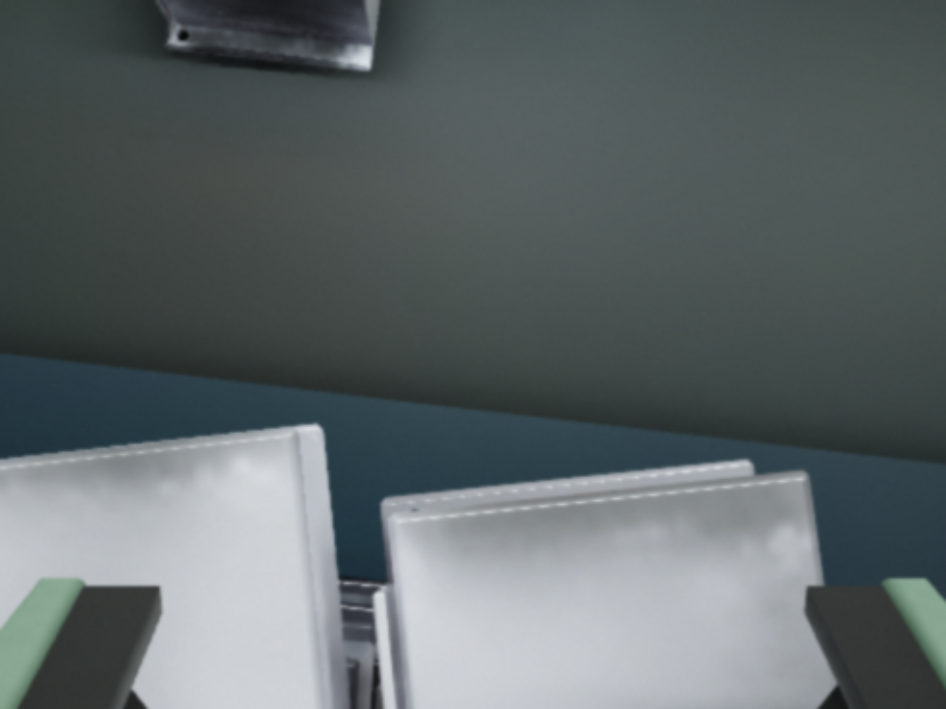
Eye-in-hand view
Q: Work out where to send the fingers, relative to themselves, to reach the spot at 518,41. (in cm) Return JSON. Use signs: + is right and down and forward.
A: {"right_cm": 1.3, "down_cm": -3.7, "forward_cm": 22.7}
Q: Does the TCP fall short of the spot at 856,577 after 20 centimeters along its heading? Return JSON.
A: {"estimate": false}
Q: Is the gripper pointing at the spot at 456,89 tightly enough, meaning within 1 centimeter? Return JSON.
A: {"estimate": false}
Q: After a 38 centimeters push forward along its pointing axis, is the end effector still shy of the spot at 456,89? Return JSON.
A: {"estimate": false}
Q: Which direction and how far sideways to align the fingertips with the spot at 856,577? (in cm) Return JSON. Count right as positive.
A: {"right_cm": 9.2}
